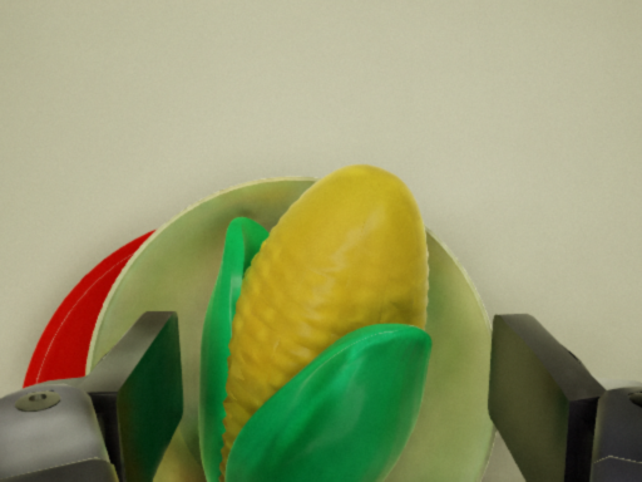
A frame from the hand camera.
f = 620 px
- How far is the toy corn cob seen at 321,398 away from point 414,161? Measure in mm.
- ~97 millimeters
- which is deeper point 577,77 or the toy corn cob seen at 321,398
- point 577,77
- Which of these is closer to the viewer: point 433,320 or point 142,54?
- point 433,320
- What depth would a depth sensor at the camera report for point 591,186? Measure in mm.
- ~186 millimeters
- Is point 414,161 nearer to the camera than point 220,275, or the other way round?
- point 220,275
- How far back from the lens is point 312,465? Measure in mm.
- ~104 millimeters
- Distance of point 142,54 relative to point 312,465? Measure in mm.
- ~130 millimeters
